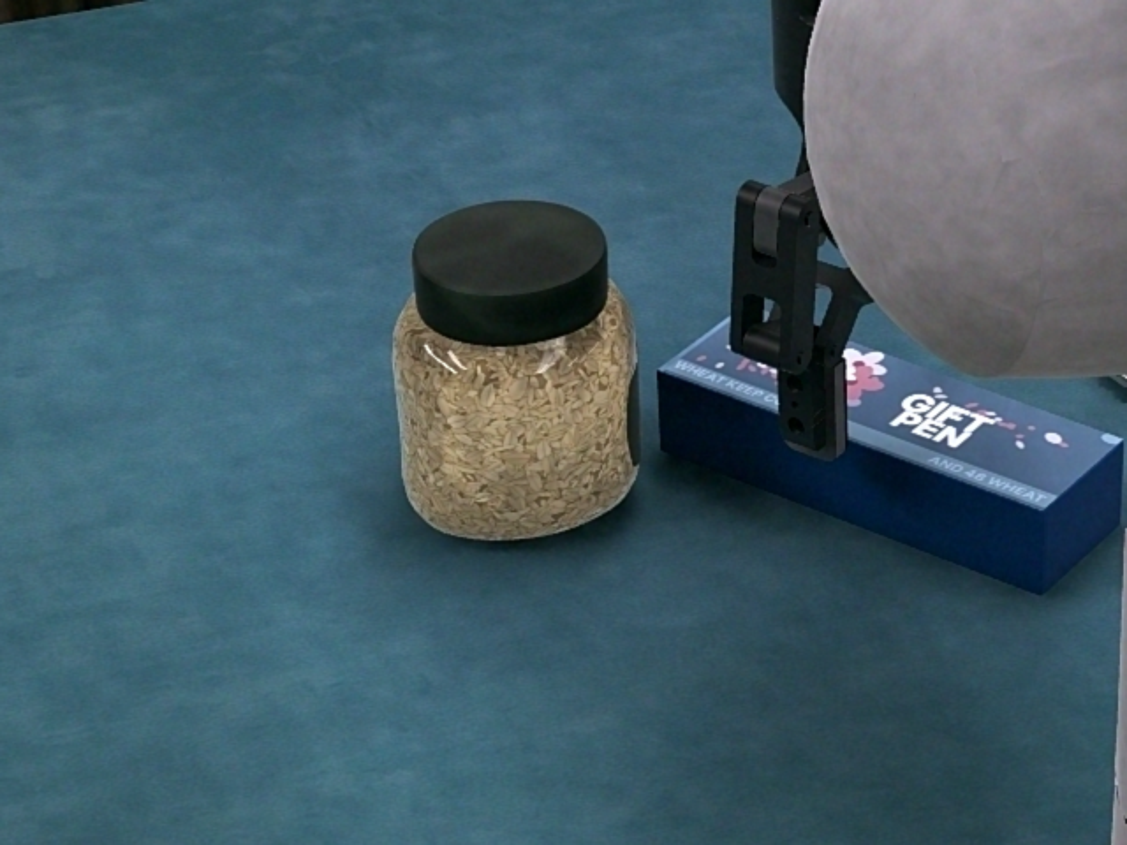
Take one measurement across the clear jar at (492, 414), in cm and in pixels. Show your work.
True size ≈ 8.1 cm
Endpoints: (399, 422), (638, 402)
Size in pixels = sqrt((638 - 399)^2 + (422 - 402)^2) = 240 px
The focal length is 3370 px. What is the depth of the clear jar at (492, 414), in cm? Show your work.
Distance = focal length * true size / size in pixels = 3370 * 8.1 / 240 = 113.7 cm
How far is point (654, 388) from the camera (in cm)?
123.2
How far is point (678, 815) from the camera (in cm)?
102.3
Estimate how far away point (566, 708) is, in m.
1.072
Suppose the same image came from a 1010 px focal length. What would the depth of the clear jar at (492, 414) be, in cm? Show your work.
Distance = focal length * true size / size in pixels = 1010 * 8.1 / 240 = 34.1 cm
